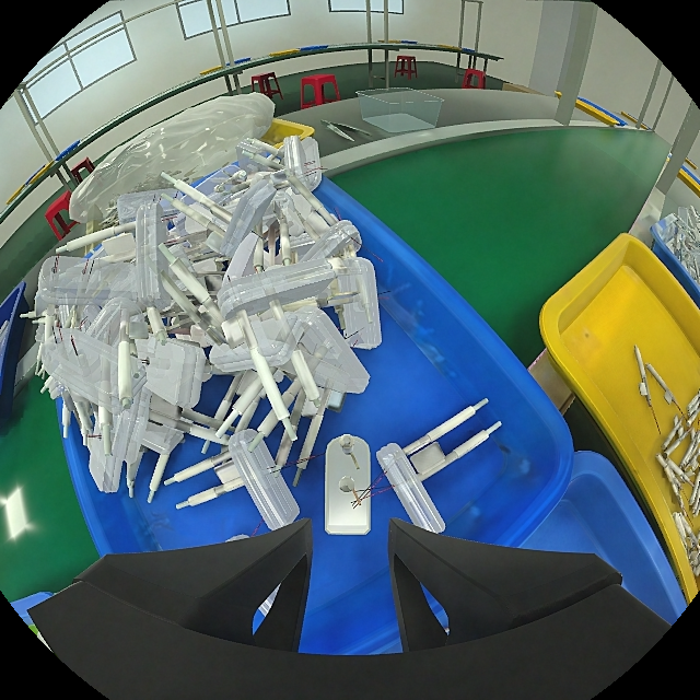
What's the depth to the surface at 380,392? It's 15.6 cm away.
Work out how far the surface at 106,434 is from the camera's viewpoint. Maybe 6.7 cm.
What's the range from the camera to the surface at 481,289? It's roughly 22.7 cm from the lens.
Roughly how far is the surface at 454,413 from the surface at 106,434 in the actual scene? My estimate is 15.7 cm.
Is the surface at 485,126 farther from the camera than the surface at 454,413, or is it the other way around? The surface at 485,126 sits farther back.
